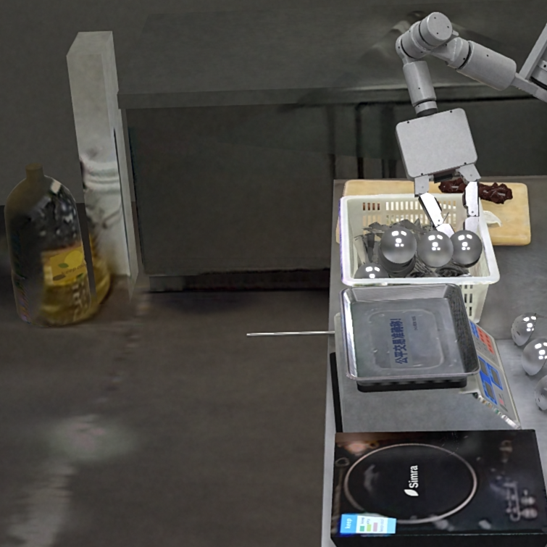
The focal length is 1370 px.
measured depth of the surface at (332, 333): 282 cm.
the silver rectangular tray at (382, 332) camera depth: 257 cm.
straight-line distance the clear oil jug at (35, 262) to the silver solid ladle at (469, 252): 190 cm.
